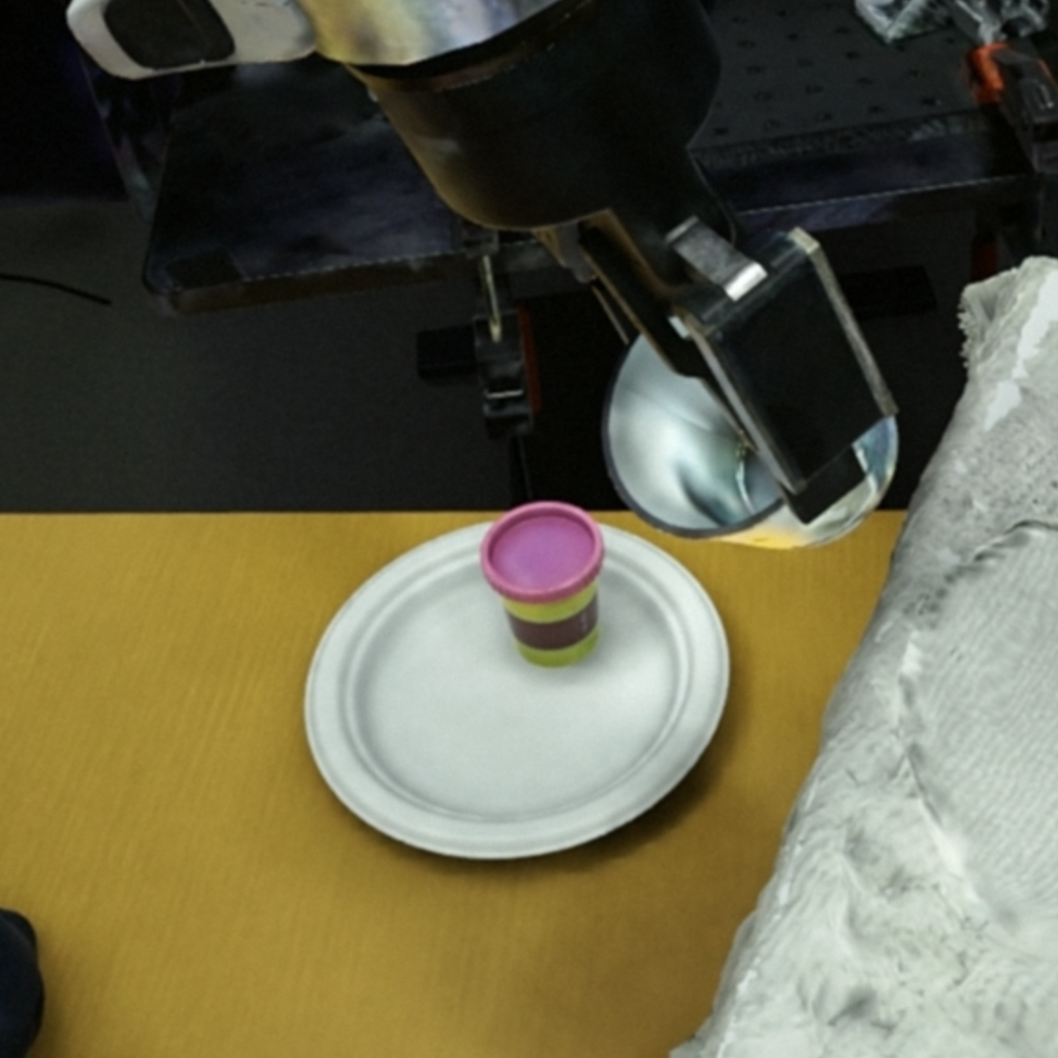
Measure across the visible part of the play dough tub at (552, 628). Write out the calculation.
Physical size ≈ 3.7 cm
Edge pixels: (511, 635), (599, 617)
Size in the image = √((599 - 511)² + (635 - 617)²) = 90 px
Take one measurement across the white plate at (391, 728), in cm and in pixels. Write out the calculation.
Physical size ≈ 17.2 cm
Edge pixels: (306, 689), (727, 689)
Size in the image = 727 - 306 = 421 px
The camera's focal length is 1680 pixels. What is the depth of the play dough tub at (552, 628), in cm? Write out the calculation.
Distance from the camera = focal length · physical size / size in the image = 1680 · 3.7 / 90 = 69.1 cm
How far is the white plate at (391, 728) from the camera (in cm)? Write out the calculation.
Distance from the camera = focal length · physical size / size in the image = 1680 · 17.2 / 421 = 68.6 cm
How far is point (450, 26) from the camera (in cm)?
32.5
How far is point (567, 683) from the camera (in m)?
0.701
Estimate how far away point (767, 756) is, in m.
0.666
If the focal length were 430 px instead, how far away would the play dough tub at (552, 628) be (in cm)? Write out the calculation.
Distance from the camera = focal length · physical size / size in the image = 430 · 3.7 / 90 = 17.7 cm
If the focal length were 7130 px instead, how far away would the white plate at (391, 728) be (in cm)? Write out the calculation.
Distance from the camera = focal length · physical size / size in the image = 7130 · 17.2 / 421 = 291.3 cm
